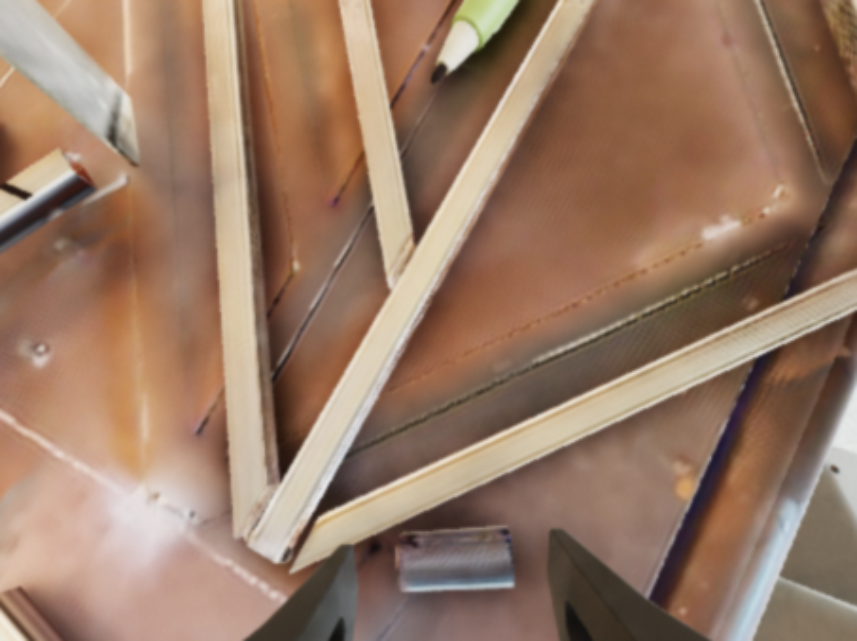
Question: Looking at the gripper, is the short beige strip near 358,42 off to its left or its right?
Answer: left

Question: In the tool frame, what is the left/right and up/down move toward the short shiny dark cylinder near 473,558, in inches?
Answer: right by 0.3 inches and down by 0.9 inches

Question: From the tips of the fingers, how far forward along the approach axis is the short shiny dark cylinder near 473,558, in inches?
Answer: 0.9 inches

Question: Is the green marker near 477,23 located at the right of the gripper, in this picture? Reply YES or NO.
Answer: YES

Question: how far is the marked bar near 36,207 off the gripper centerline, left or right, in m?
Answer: left by 0.142 meters

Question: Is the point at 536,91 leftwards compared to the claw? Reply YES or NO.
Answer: NO

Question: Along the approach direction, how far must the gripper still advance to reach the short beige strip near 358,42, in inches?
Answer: 4.9 inches

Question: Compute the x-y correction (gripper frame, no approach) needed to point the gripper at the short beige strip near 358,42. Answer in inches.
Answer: left by 1.3 inches and up by 5.2 inches

